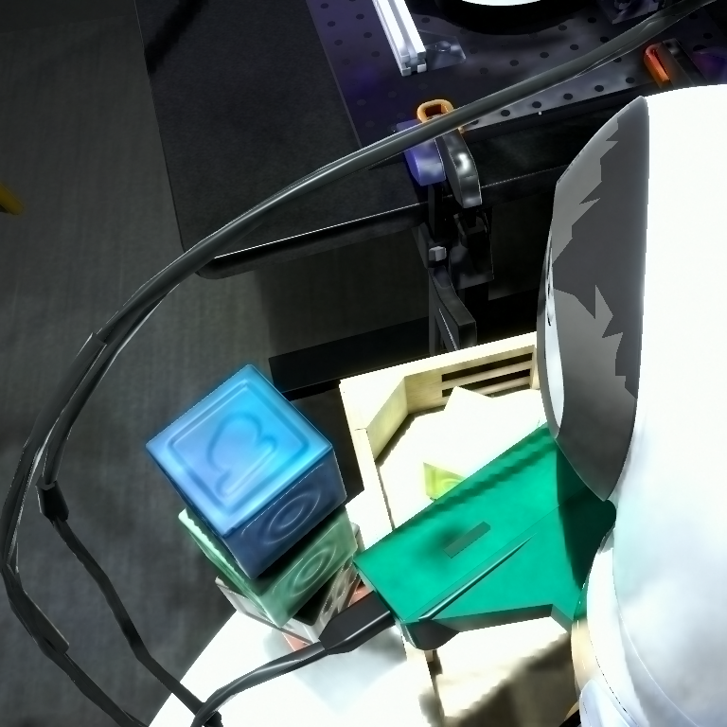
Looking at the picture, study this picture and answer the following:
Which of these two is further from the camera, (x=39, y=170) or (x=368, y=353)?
(x=39, y=170)

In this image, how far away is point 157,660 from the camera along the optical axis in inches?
47.85

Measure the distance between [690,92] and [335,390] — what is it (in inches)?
47.05

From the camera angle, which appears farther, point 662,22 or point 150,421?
point 150,421

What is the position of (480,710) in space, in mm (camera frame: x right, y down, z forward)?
(63, 188, 477)

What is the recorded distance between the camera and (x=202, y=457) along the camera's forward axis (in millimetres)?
338

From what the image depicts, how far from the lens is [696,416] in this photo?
0.156 metres

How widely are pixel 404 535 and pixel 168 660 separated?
3.276 ft

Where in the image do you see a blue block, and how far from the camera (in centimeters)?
[243,496], 32.8 centimeters

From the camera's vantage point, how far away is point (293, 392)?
4.425 feet

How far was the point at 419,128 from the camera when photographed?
0.209m

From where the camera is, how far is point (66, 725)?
1.182 meters

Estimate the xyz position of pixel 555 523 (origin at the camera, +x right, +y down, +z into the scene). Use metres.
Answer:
(0.068, 0.056, 0.311)

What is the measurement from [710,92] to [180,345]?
1.321 metres

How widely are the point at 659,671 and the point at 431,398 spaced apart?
1.220 ft

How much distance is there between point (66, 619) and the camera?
125.7 centimetres

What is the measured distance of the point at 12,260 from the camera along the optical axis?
161.6 cm

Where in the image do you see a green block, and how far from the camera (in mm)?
(287,585), 381 mm
